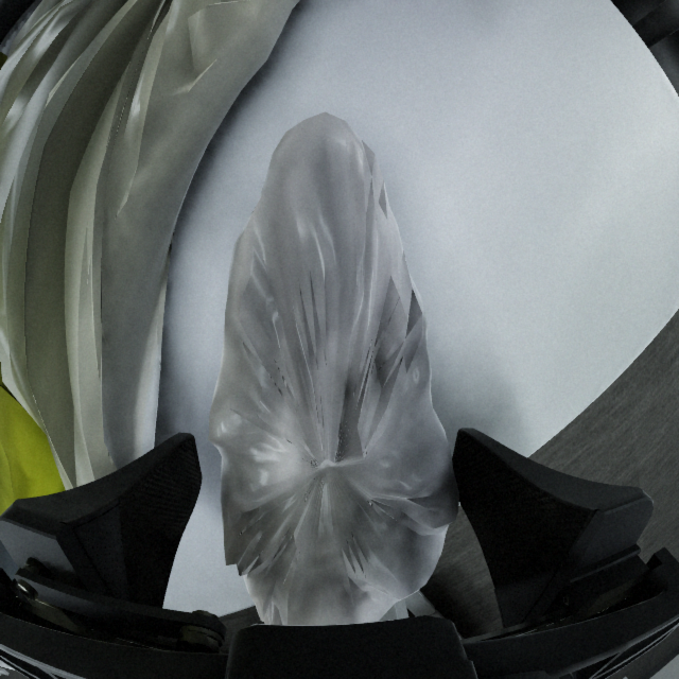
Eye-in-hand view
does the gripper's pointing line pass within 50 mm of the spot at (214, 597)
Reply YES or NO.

NO

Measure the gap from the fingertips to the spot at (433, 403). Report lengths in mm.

About 52 mm

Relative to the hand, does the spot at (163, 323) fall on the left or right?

Left

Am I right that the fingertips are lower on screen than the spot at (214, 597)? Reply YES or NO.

NO

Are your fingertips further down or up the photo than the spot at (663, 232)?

Down

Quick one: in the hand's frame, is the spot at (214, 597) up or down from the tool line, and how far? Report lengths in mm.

115 mm down

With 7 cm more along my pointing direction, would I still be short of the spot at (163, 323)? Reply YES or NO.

NO

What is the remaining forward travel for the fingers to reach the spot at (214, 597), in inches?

About 0.4 in

